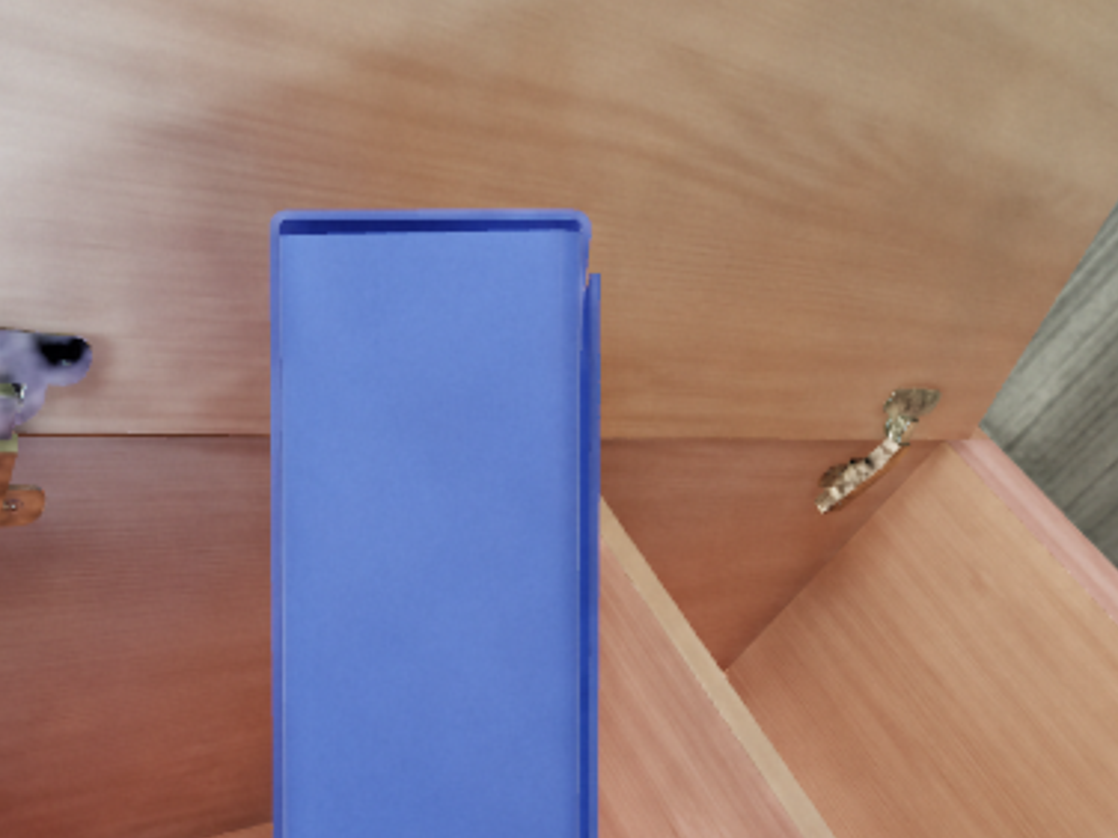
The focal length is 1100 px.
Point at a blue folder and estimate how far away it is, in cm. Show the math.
Pixel: (408, 655)
Edges: (274, 731), (596, 731)
Span in pixels = 596 − 274 = 322 px
Actual span ≈ 3.9 cm
Depth = focal length × actual span ÷ span in pixels = 1100 × 3.9 ÷ 322 = 13.3 cm
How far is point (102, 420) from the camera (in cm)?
41.0
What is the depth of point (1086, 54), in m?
0.639
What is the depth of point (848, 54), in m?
0.525
